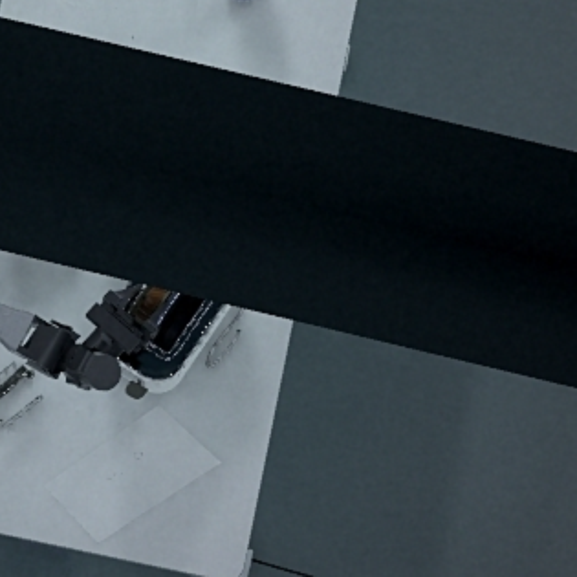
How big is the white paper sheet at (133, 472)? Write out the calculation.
Real size ≈ 23.9 cm
Edges: (71, 516), (189, 434)
Size in the image = √((189 - 71)² + (516 - 434)²) = 144 px
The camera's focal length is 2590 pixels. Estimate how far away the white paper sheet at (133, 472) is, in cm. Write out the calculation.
Depth = focal length × real size / size in the image = 2590 × 23.9 / 144 = 429.9 cm
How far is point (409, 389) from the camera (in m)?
5.14
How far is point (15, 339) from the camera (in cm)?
403.5
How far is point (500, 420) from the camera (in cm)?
512.6
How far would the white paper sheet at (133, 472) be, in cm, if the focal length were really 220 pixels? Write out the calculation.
Depth = focal length × real size / size in the image = 220 × 23.9 / 144 = 36.5 cm
